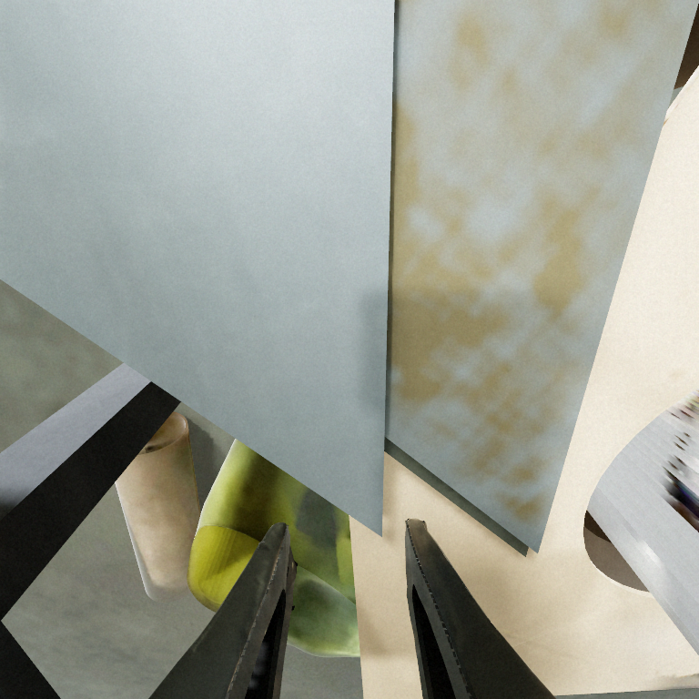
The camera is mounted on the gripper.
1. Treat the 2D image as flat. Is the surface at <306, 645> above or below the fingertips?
below
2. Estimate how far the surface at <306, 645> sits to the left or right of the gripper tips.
left: 50 millimeters
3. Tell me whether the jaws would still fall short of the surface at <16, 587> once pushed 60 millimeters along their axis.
nope
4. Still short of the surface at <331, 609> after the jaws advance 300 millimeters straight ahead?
nope
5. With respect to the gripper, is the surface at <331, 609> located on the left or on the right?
left
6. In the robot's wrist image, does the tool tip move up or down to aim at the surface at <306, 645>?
down
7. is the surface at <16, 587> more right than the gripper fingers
nope
